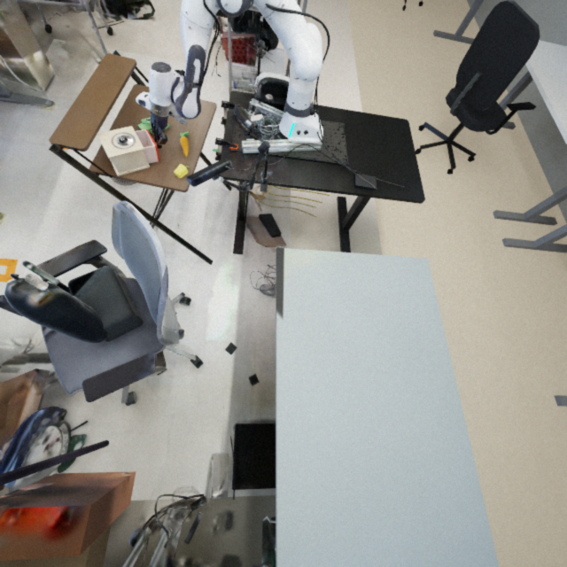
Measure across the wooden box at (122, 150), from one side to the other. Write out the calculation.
Actual span ≈ 15.4 cm
Opposite edges: (108, 157), (140, 142)
Span in the image = √((140 − 108)² + (157 − 142)²) = 35 px
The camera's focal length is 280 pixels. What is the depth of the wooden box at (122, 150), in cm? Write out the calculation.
Depth = focal length × actual span ÷ span in the image = 280 × 15.4 ÷ 35 = 123.2 cm
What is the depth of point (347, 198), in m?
2.41
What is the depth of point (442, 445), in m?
1.05
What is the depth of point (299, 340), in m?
1.11
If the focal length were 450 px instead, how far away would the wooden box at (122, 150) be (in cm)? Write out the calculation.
Depth = focal length × actual span ÷ span in the image = 450 × 15.4 ÷ 35 = 198.0 cm
